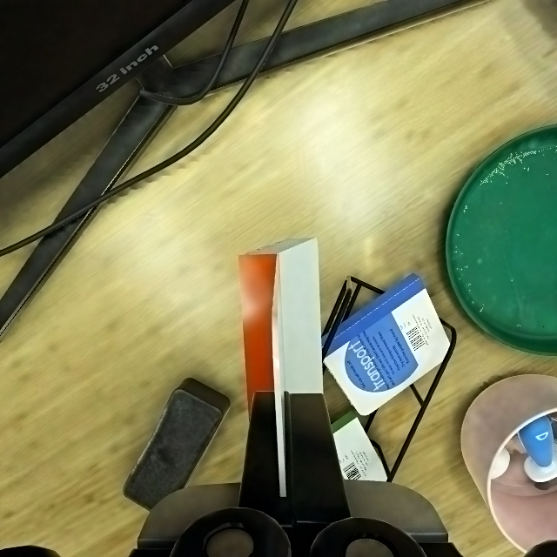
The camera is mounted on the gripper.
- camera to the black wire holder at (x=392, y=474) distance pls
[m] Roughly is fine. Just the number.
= 0.35
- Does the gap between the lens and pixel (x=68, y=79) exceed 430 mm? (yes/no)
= no
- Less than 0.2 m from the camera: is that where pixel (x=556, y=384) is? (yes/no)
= no
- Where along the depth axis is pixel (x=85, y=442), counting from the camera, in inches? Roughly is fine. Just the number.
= 17
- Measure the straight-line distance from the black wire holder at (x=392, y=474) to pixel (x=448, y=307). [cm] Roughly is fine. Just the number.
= 15
